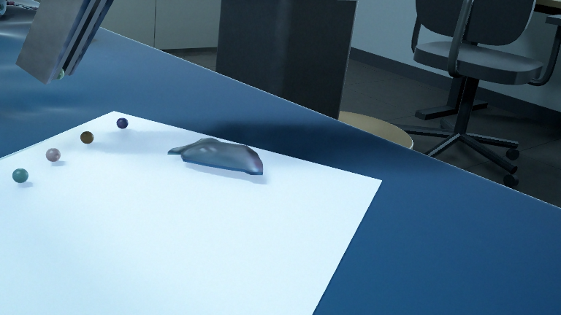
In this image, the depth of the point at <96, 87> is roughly 487 mm.
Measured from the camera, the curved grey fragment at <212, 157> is 349 mm away.
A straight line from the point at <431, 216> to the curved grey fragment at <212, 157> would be 135 mm long.
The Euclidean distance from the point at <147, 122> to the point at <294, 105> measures 144 mm.
